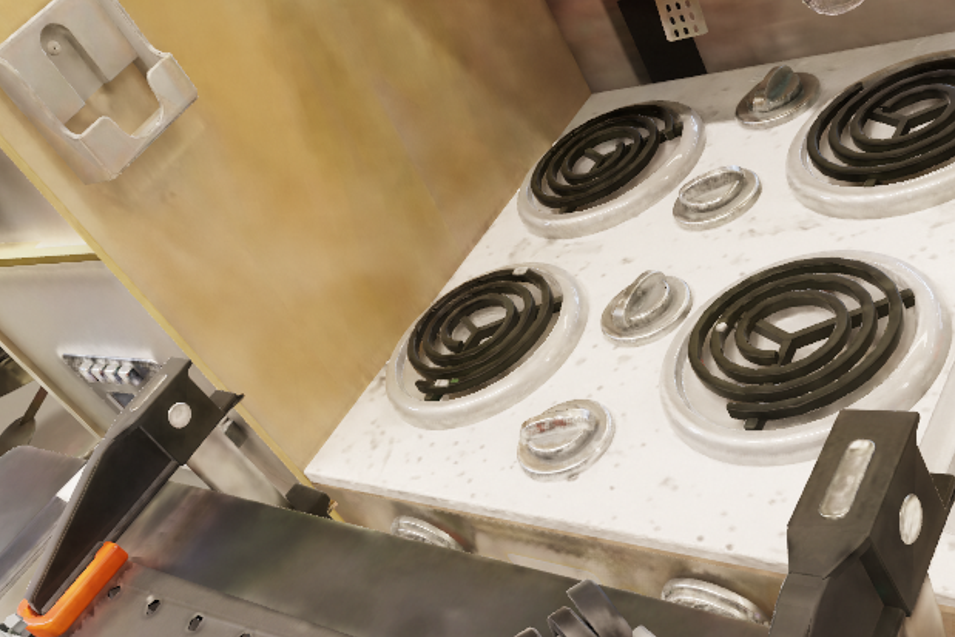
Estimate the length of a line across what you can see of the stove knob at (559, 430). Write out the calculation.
Physical size ≈ 3.7 cm
Edges: (529, 446), (593, 414)
Size in the image = sqrt((593 - 529)^2 + (446 - 414)^2) = 72 px
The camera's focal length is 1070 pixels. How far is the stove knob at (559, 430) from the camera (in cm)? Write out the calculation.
Depth = focal length * physical size / size in the image = 1070 * 3.7 / 72 = 55.0 cm
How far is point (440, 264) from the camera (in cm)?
72.3
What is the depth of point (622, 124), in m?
0.730
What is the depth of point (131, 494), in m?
0.378
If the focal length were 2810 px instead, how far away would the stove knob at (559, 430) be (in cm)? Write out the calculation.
Depth = focal length * physical size / size in the image = 2810 * 3.7 / 72 = 144.4 cm
